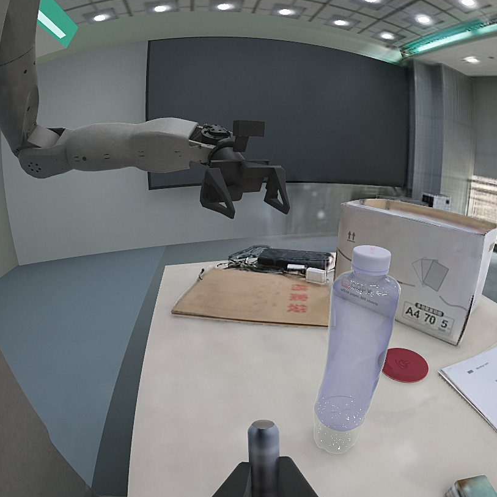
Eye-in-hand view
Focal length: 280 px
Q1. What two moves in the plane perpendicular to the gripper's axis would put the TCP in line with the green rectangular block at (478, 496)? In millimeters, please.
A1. right 207 / down 171

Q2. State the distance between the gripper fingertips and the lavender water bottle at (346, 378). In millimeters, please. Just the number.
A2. 176

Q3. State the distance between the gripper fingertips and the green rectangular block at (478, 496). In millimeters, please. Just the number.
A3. 280

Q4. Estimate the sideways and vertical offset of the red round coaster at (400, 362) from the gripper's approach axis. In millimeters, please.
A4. right 215 / down 123

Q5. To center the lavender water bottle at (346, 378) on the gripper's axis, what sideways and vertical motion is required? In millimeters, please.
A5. right 66 / down 47

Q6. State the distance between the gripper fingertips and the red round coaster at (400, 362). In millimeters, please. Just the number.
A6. 425

